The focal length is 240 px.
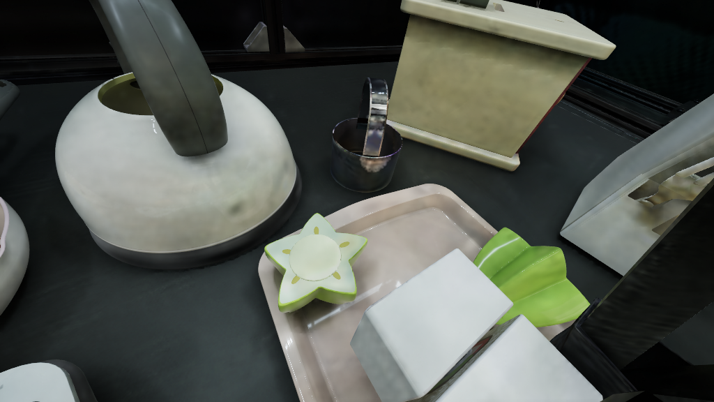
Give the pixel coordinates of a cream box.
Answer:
[498,72]

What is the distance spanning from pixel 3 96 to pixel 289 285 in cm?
22.5

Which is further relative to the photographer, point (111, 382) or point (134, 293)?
point (134, 293)

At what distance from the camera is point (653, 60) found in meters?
0.458

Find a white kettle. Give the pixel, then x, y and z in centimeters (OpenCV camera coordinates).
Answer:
(191, 193), at (-7.7, -0.3, 11.2)

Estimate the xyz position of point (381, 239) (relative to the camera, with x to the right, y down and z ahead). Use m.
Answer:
(0.016, 0.026, 0.162)

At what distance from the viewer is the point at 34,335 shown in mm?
106

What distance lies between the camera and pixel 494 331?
2.79 inches

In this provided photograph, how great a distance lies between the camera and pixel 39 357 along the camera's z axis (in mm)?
101

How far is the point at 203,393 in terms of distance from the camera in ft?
0.330

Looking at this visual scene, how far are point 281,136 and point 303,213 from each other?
54 mm

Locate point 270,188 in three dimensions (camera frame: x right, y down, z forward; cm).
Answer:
(-5.1, -0.8, 14.1)

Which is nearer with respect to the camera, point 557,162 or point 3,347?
point 3,347

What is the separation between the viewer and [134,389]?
3.88 inches

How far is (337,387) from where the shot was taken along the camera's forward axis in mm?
106

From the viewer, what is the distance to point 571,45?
164 mm

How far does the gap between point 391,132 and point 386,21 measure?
0.302m

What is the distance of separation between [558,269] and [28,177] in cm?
32.0

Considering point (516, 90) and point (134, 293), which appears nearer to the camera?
point (134, 293)
